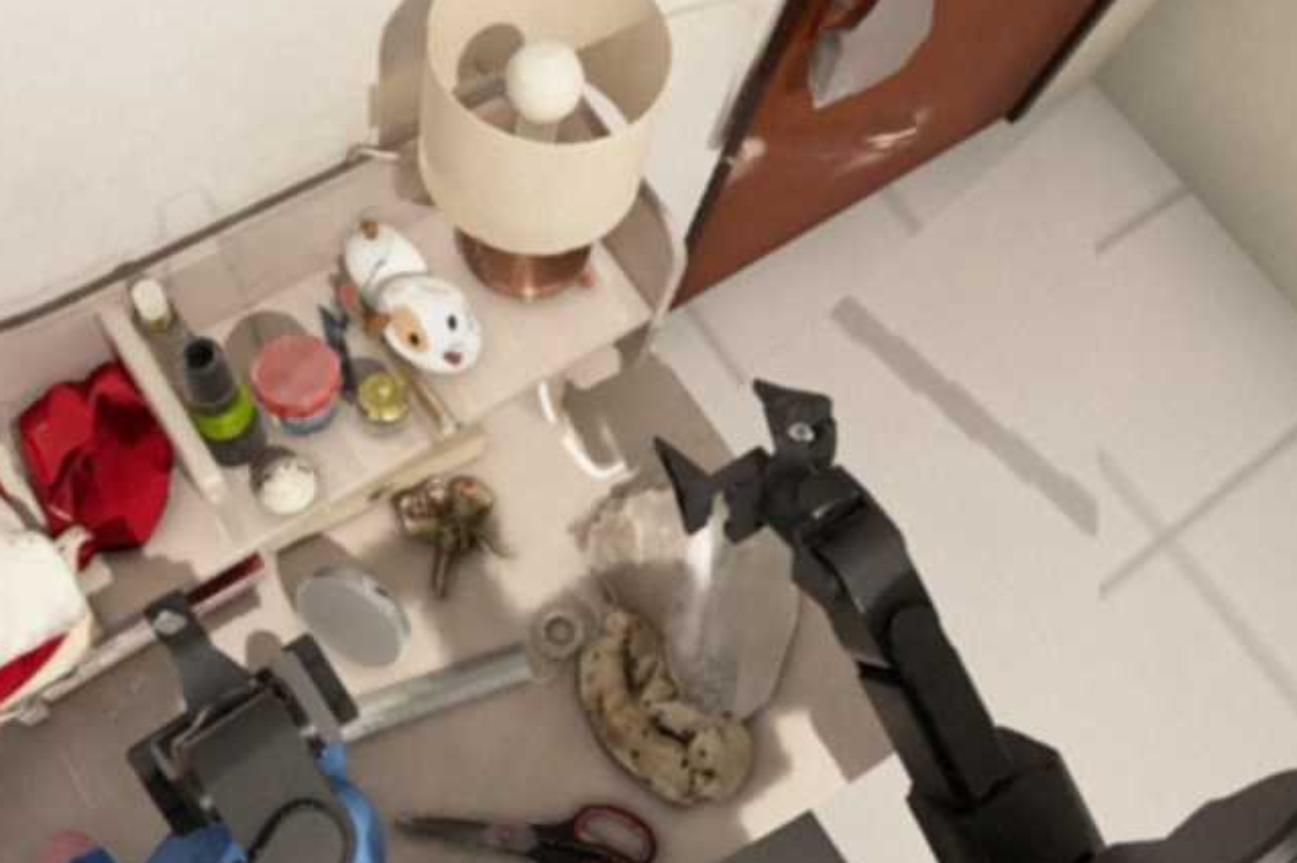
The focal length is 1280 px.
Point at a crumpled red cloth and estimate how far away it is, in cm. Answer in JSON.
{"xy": [78, 440], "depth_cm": 95.7}
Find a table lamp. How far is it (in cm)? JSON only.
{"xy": [587, 31], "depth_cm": 97.1}
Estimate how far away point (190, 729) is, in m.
0.785
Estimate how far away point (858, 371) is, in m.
2.125
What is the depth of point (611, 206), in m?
0.934
